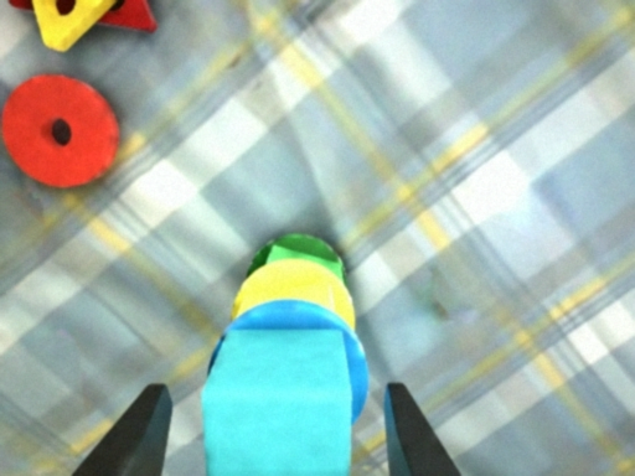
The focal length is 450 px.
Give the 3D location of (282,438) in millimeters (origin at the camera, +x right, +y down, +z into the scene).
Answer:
(-7, 40, 92)

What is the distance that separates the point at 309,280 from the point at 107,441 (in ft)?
0.26

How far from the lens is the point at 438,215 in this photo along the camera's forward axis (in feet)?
0.65

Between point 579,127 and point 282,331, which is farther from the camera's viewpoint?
point 579,127

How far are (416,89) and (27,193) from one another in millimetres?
171

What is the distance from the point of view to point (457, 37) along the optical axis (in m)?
0.18

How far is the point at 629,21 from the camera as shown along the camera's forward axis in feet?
0.59

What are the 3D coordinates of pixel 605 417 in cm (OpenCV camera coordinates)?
(14.0, 8.7, 22.1)

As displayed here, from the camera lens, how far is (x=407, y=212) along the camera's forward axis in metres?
0.20

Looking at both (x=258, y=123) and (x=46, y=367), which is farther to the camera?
(x=46, y=367)

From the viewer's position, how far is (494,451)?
0.23 m

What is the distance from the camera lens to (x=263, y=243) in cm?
20.1

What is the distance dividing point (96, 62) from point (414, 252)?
0.510 feet

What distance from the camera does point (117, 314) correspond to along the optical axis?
0.21m

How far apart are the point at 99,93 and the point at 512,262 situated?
191 millimetres

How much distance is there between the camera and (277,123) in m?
0.19
